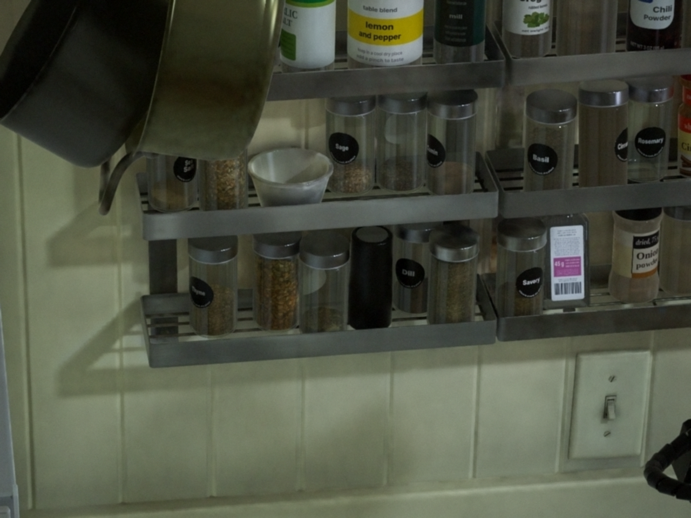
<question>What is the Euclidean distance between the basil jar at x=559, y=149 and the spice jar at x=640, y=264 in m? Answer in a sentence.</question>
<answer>I'd say 0.17 m.</answer>
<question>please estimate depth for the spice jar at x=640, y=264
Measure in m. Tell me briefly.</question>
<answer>Roughly 2.54 m from the viewpoint.</answer>
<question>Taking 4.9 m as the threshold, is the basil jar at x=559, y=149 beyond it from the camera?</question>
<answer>no</answer>
